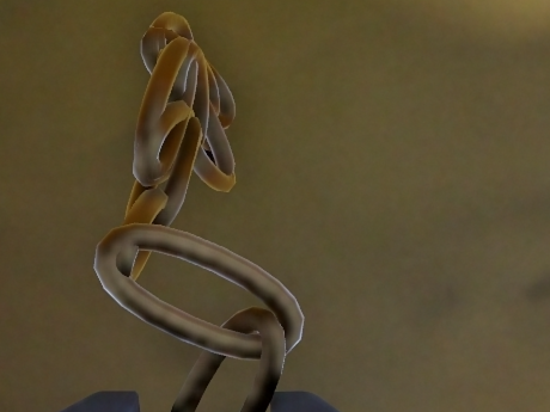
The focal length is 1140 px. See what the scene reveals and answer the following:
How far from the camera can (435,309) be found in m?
0.153

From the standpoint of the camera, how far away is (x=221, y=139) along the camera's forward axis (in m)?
0.094

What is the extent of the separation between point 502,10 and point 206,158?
62 mm

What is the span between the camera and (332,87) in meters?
0.142

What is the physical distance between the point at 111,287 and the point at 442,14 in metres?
0.084

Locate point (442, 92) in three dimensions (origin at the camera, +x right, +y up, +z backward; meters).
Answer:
(0.021, 0.014, -0.142)

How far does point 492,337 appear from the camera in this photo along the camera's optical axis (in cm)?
15.4

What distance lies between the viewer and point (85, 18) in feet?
0.455

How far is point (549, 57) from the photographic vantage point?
14.1cm

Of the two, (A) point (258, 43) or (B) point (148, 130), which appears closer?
(B) point (148, 130)

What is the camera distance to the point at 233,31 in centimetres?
13.9

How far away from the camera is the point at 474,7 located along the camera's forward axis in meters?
0.139

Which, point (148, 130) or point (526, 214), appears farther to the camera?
point (526, 214)

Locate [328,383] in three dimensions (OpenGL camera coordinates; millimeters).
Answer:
(7, -25, -157)

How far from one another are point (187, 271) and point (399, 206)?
0.096 feet
